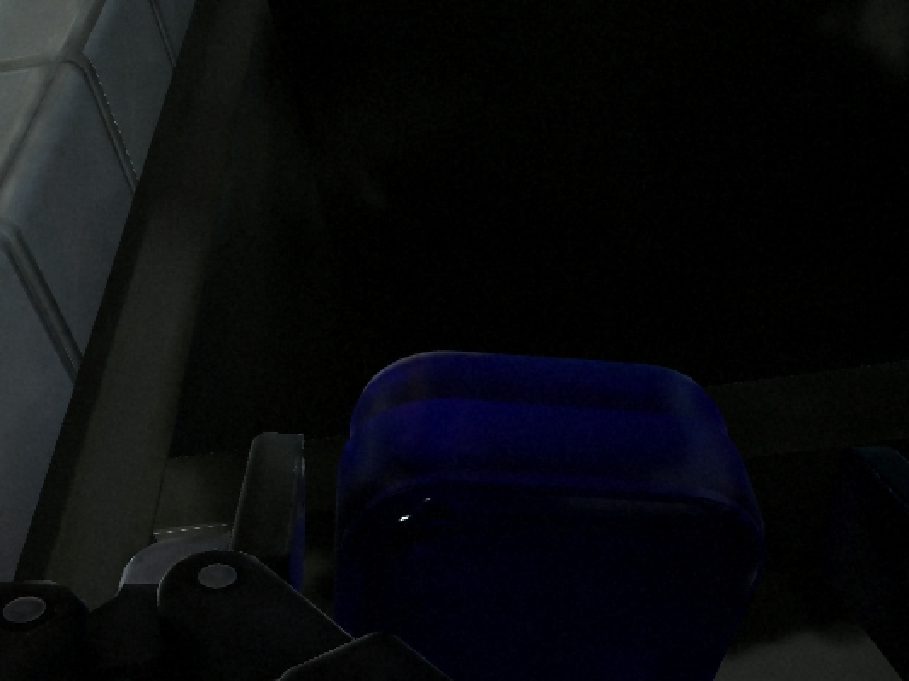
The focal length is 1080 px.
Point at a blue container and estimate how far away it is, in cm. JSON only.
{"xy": [498, 371], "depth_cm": 16.5}
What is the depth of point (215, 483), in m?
0.206
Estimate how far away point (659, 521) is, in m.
0.151
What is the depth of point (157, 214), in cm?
28.4
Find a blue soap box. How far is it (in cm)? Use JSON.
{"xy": [655, 555], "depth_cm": 15.6}
